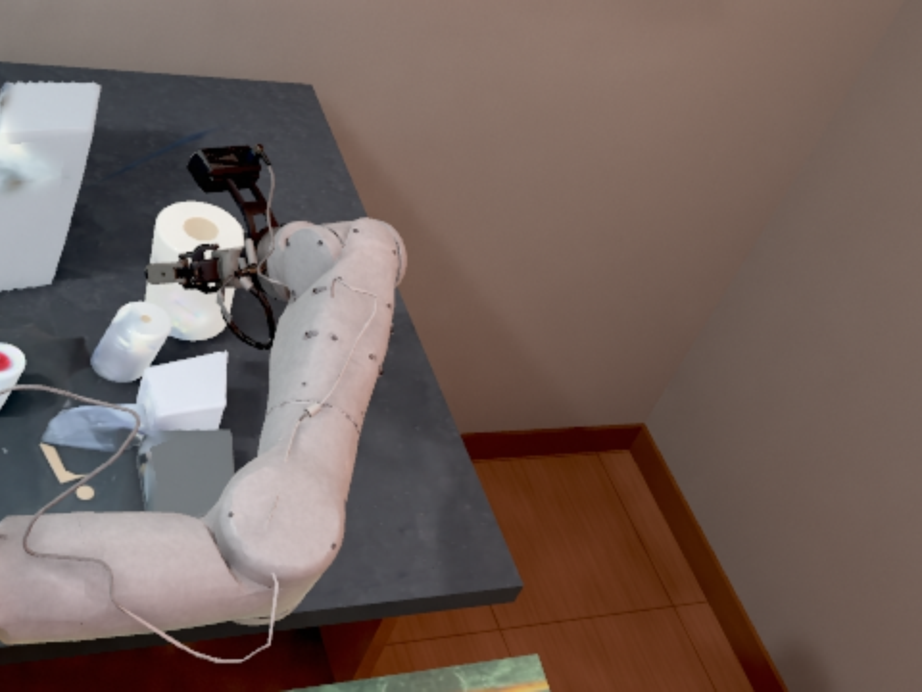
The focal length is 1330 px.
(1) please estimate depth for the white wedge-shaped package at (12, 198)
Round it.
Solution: around 1.4 m
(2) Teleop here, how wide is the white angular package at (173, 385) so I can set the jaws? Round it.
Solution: around 0.1 m
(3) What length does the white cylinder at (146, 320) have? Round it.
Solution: around 0.1 m
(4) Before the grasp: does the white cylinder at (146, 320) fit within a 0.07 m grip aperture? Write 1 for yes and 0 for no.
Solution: 1
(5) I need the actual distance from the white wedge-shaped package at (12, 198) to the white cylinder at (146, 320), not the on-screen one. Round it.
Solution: around 0.2 m
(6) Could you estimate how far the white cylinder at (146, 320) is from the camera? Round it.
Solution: around 1.5 m
